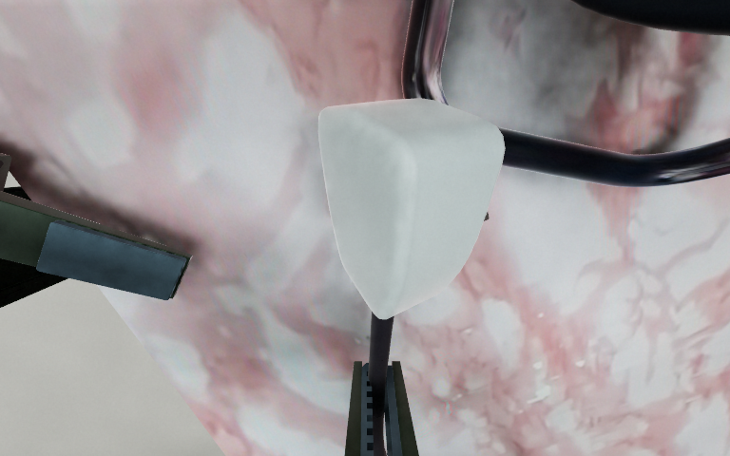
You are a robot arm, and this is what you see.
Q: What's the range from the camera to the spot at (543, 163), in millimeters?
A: 124 mm.
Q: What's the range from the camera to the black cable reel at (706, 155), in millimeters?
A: 122 mm.
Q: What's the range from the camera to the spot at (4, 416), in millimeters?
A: 972 mm.
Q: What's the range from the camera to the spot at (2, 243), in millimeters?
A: 93 mm.
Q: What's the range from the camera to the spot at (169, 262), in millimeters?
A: 109 mm.
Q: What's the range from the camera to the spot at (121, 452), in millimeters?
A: 1077 mm.
